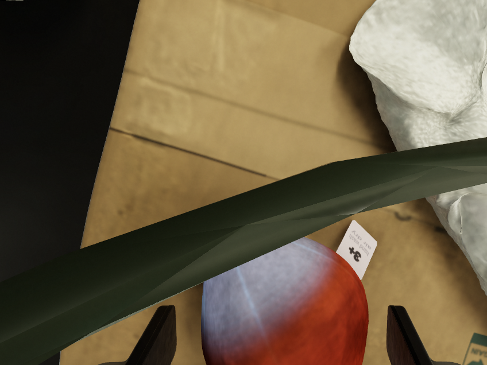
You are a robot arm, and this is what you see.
How far are the pincers' tips from pixel column 106, row 57? Answer in a sentence.
Distance from the claw tips to pixel column 106, row 57 is estimated at 37.7 cm.

Identify whether pixel column 151, row 30 is left or right of the gripper in the image. Answer in a sentence.
The side of the gripper that pixel column 151, row 30 is on is the left.

I want to point straight at pixel column 159, row 100. In my camera view, up or down? Answer in a sentence.
To point straight at pixel column 159, row 100, the robot's hand shifts in its camera picture up.

Report the distance pixel column 159, row 100 lies ahead of the fingertips along the gripper's heading. Answer in a sentence.
Depth-wise, along the approach, pixel column 159, row 100 lies in front of the fingers by 2.5 cm.

left or right to line up w/ pixel column 159, row 100? Answer in a sentence.
For alignment with pixel column 159, row 100, the direction of travel is left.

